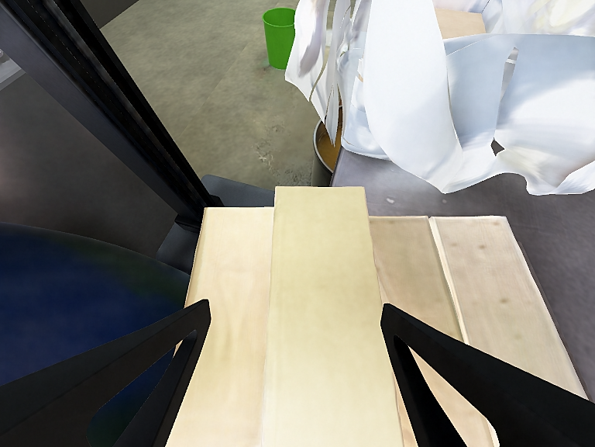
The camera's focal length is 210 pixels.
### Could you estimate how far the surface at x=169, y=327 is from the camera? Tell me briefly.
Somewhere near 7.6 cm.

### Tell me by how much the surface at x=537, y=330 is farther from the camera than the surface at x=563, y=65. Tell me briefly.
Around 5.6 cm deeper.

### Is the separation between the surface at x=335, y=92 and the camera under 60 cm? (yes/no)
Yes

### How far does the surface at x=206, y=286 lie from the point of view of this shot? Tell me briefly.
18.8 cm or so.

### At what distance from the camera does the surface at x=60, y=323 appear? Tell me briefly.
19.5 cm from the camera.

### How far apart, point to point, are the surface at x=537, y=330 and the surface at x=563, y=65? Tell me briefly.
Approximately 18.9 cm.

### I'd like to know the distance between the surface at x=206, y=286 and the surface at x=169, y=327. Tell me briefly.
Around 11.8 cm, point to point.

